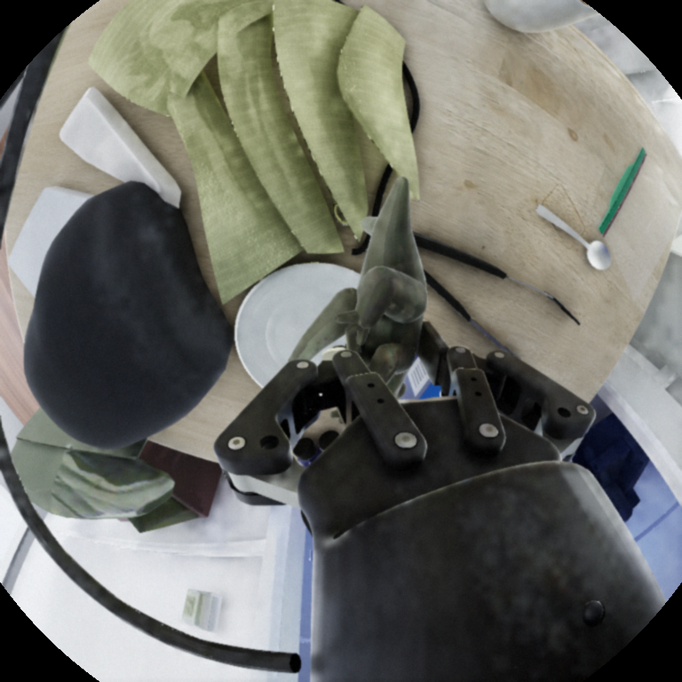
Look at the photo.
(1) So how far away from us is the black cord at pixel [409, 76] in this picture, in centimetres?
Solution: 16.7 cm
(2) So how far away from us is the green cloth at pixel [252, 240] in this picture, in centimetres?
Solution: 21.0 cm
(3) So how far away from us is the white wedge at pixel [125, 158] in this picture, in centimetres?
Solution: 17.0 cm
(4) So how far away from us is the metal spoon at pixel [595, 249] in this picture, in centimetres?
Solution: 24.4 cm
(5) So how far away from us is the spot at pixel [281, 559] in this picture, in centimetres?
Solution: 59.5 cm
